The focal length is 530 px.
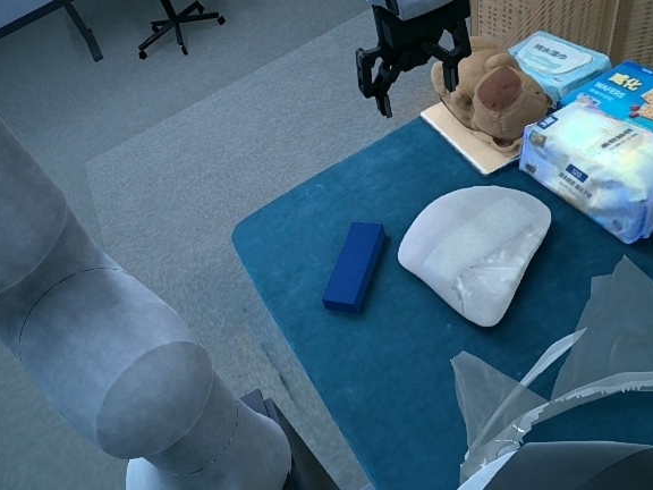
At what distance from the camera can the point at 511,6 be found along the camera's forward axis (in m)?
1.513

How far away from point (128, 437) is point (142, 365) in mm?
48

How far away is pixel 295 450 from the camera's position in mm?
701

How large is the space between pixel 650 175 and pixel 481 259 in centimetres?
23.3

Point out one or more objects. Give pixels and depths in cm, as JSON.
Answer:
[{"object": "blue block", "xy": [337, 293], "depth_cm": 77.0}, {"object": "translucent plastic bag", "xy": [621, 348], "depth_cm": 56.8}, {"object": "white pack", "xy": [478, 245], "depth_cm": 74.5}]

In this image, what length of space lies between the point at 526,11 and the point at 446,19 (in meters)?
1.055

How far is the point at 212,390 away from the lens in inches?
19.63

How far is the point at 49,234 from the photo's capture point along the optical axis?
320 mm

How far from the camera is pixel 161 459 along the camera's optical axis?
0.490 metres

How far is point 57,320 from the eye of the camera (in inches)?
14.10

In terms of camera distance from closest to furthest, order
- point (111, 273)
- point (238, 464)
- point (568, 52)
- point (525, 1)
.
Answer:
point (111, 273), point (238, 464), point (568, 52), point (525, 1)

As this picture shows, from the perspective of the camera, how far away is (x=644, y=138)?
0.751 metres

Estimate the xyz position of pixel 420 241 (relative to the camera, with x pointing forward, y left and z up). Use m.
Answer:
(0.791, -0.137, 0.006)

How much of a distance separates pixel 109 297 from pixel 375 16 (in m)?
0.463

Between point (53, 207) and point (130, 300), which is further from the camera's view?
point (130, 300)

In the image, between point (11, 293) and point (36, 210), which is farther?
point (11, 293)

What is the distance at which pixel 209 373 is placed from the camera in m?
0.375

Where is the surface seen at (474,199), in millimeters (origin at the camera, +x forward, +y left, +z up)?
(804, -219, 68)
